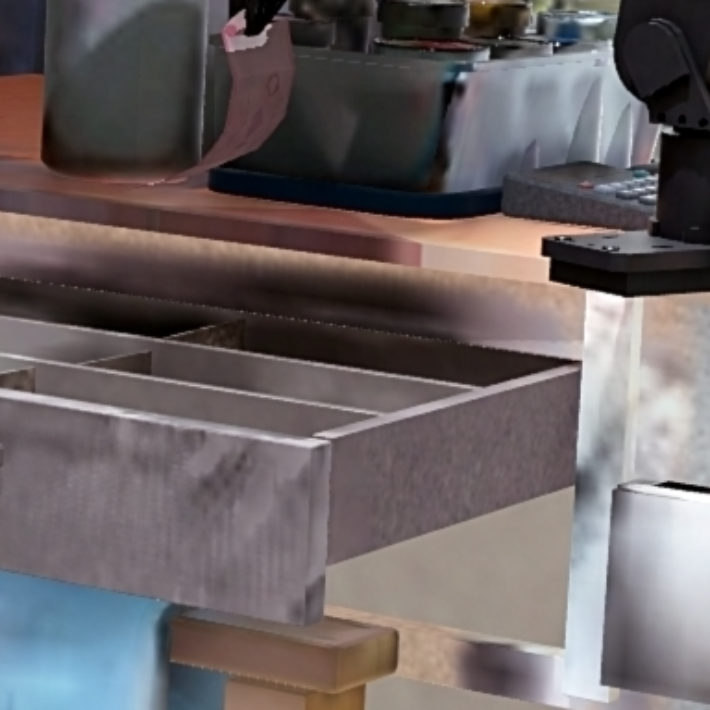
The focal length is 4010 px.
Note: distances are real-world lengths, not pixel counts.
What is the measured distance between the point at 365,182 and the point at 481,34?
0.179m

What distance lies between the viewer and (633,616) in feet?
7.358

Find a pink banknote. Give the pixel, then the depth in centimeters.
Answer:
[252,80], 240.7 centimeters

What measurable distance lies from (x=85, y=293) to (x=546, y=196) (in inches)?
11.87

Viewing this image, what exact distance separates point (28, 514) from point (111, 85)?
17.24 inches

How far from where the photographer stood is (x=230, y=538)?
2.077 metres

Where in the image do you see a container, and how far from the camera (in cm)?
(95,12), 249.6 cm

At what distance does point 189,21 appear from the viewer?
98.98 inches

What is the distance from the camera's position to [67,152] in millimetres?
2518

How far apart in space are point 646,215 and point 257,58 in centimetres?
25.2

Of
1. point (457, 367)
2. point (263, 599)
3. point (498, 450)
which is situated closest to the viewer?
point (263, 599)

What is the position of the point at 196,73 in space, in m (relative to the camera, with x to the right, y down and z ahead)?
(-0.100, -0.178, 2.529)

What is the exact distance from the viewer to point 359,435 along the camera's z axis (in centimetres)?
208.4

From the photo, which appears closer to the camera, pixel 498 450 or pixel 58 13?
pixel 498 450

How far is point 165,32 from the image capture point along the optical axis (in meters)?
2.502

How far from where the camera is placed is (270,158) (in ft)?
8.120

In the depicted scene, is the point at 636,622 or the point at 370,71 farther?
the point at 370,71

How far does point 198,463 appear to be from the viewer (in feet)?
6.830

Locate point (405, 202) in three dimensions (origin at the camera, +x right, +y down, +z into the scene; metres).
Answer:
(0.031, -0.092, 2.418)
